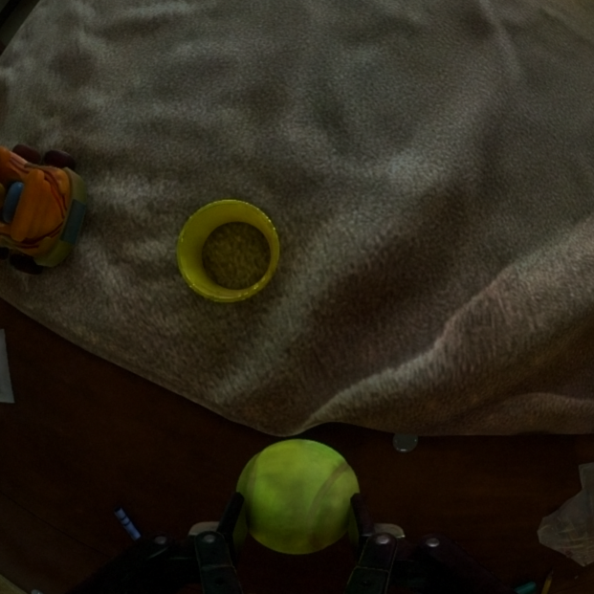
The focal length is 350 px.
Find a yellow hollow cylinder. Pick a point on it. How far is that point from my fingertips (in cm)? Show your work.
Where the fingertips would meet: pixel (297, 506), depth ~ 14.5 cm
Yellow hollow cylinder: pixel (200, 278), depth ~ 20.9 cm
Ahead = object depth - fingertip depth = 20.9 - 14.5 = 6.4 cm
Right of the fingertips ~ -6.1 cm
Down from the fingertips ~ -11.3 cm
Straight-line distance = sqrt(ahead**2 + right**2 + down**2) = sqrt(6.4**2 + (-6.1)**2 + (-11.3)**2) = 14.3 cm
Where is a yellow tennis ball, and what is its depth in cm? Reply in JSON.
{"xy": [315, 500], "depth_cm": 12.8}
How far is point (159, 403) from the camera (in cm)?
21.9
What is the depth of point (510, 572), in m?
0.198
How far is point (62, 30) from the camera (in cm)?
25.6
